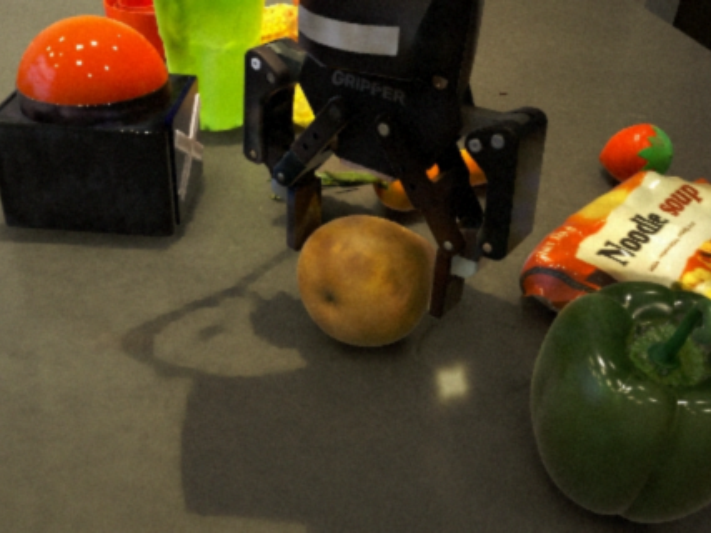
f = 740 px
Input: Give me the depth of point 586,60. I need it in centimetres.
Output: 79.0
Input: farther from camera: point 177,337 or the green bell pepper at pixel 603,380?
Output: point 177,337
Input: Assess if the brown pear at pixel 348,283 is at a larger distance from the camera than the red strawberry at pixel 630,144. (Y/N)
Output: N.
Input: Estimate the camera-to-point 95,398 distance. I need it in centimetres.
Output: 34.4
